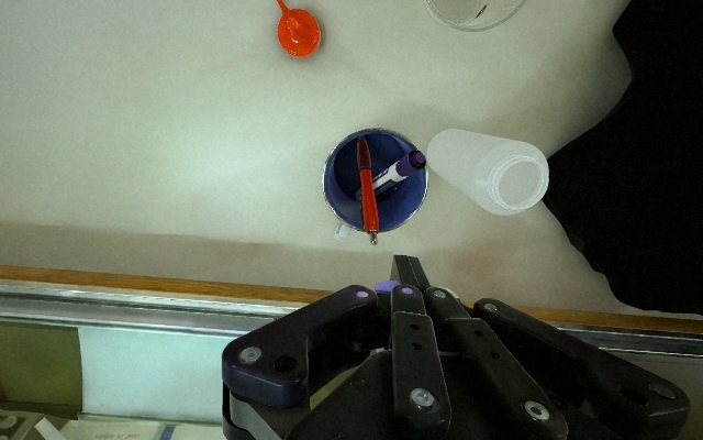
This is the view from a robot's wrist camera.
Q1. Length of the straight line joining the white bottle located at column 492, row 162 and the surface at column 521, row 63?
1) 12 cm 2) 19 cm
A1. 2)

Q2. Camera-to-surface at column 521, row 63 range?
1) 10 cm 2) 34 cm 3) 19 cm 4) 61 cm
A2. 2)

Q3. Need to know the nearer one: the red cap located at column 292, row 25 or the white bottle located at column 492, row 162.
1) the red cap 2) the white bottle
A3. 2)

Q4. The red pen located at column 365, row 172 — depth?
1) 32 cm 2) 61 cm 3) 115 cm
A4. 1)

